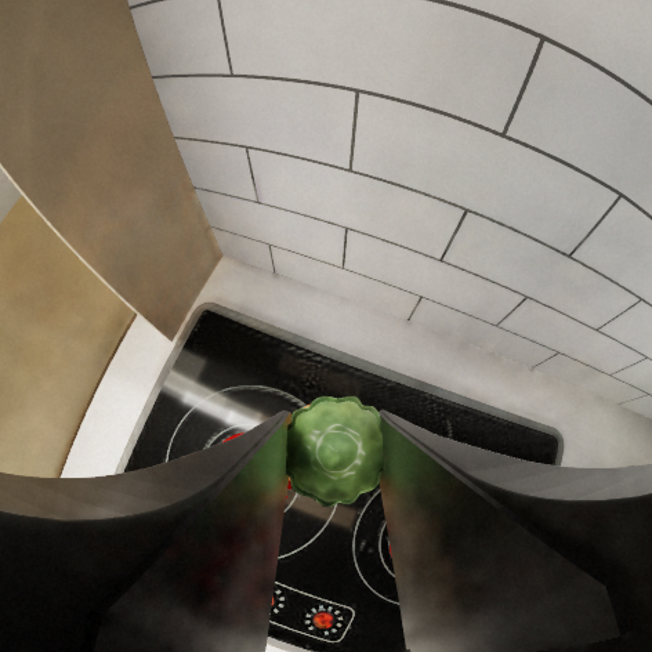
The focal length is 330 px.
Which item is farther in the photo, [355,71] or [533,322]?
[533,322]

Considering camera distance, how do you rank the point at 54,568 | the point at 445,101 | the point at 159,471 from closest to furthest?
the point at 54,568
the point at 159,471
the point at 445,101

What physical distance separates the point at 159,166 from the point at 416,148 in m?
0.121

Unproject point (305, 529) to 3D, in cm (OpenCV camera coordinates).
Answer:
(-1.1, 11.5, 16.2)

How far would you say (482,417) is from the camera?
18.7cm

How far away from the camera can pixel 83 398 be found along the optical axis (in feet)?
0.605

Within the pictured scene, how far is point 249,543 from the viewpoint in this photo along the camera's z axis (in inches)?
1.79

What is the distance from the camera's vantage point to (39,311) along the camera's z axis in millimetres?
132

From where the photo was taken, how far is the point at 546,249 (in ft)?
0.373

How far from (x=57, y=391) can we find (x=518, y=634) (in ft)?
0.777

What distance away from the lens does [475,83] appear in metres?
0.071

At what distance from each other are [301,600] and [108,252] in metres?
0.212

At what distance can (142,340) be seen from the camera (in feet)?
0.688

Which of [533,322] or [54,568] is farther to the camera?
[533,322]

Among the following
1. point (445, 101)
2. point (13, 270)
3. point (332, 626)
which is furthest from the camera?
point (332, 626)

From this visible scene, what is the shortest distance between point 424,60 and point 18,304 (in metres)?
0.204

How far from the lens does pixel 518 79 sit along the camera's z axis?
63mm

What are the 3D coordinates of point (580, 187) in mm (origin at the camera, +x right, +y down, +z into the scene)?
(87, -47, 82)

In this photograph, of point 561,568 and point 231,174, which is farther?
point 231,174

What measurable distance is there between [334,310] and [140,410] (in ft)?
0.489

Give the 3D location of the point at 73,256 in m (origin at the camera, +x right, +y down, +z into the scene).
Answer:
(-0.143, -0.039, 0.145)

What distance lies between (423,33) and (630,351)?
0.195 m

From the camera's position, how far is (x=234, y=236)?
0.206m
